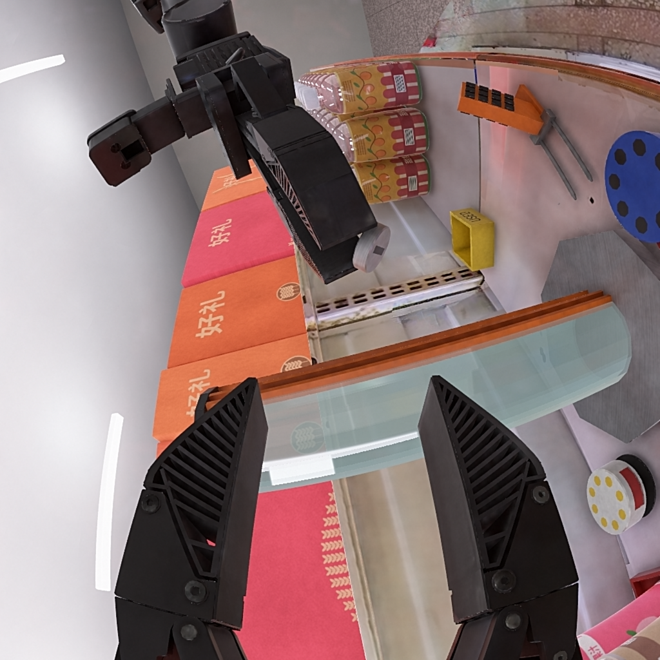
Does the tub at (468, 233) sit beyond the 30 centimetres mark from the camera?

yes

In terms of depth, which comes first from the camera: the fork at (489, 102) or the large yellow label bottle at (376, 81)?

fork

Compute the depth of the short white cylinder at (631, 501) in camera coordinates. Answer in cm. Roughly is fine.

15

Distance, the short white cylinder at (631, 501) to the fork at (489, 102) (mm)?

319

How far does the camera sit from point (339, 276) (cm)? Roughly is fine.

16

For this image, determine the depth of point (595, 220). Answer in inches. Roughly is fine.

7

